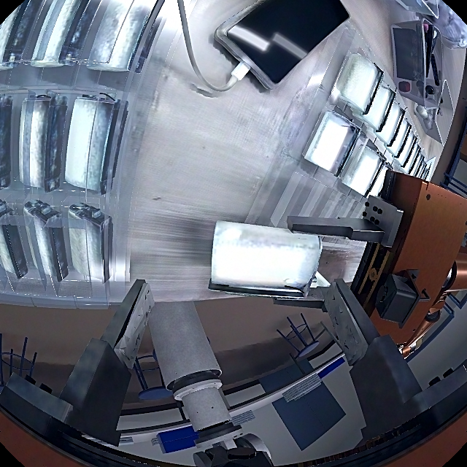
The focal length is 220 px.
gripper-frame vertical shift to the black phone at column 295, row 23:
7.4 in up.
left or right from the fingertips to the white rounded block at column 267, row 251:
Right.
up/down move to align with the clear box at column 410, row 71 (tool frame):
8.3 in up.
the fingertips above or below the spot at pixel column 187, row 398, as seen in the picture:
Above.
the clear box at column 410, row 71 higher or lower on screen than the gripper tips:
Higher.
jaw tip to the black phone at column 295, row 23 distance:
9.3 in.
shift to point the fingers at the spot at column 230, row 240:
0.2 in to the left, 0.3 in up.
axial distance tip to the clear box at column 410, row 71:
8.2 in.
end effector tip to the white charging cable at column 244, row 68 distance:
7.2 in.
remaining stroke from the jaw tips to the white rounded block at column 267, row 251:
1.4 in.
